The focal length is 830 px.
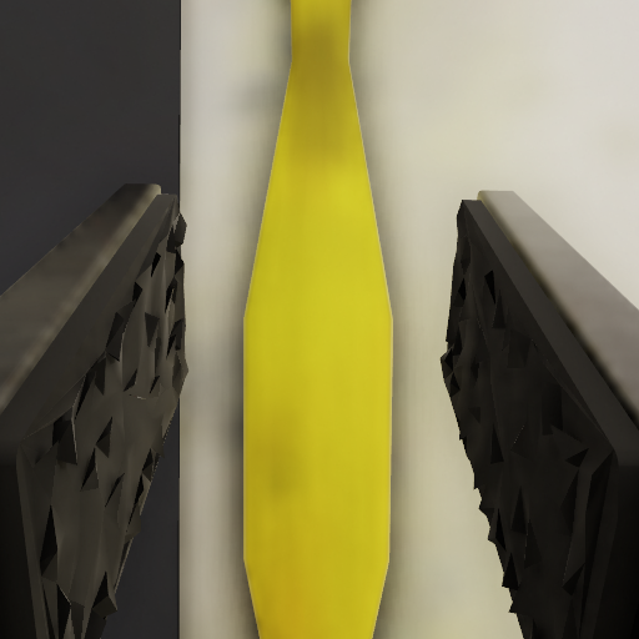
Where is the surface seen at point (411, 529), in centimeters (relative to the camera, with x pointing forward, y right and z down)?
(12.4, 1.4, 3.1)

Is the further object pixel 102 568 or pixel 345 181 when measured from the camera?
pixel 345 181

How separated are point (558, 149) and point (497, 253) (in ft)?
0.253

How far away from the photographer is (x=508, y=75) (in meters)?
0.144

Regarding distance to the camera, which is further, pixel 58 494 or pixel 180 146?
pixel 180 146

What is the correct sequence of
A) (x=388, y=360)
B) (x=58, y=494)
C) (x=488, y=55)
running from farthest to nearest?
(x=488, y=55), (x=388, y=360), (x=58, y=494)

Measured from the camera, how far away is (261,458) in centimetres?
11.7

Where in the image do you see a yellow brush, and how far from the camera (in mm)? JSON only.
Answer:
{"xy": [312, 451], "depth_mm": 115}

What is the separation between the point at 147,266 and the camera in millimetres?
72

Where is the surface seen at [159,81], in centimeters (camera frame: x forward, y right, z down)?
(14.0, -2.7, -4.1)

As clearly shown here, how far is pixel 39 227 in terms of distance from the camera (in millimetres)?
133

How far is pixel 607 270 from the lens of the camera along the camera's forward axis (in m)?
0.135

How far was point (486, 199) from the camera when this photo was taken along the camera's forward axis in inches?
3.40

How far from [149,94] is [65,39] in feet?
0.060

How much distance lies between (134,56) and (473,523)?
0.095 m

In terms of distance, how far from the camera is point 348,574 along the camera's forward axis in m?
0.112

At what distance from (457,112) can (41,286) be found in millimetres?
98

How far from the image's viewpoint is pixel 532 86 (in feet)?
0.470
